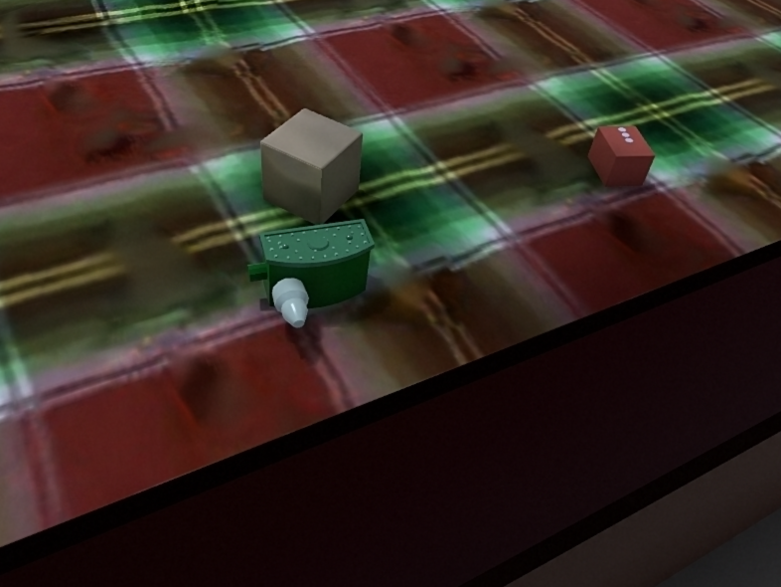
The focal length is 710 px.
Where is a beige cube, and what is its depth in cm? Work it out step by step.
Location: (299, 149)
Edges: (289, 211), (329, 118)
Size in pixels = √((329 − 289)² + (211 − 118)²) = 101 px
Actual size ≈ 3.6 cm
Distance = focal length × actual size / size in pixels = 710 × 3.6 / 101 = 25.3 cm
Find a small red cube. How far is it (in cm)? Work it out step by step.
Location: (631, 158)
Edges: (588, 156), (654, 156)
Size in pixels = 654 − 588 = 66 px
Actual size ≈ 2.8 cm
Distance = focal length × actual size / size in pixels = 710 × 2.8 / 66 = 30.1 cm
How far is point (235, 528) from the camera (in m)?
0.214
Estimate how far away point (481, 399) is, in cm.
23.9
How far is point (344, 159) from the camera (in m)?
0.244
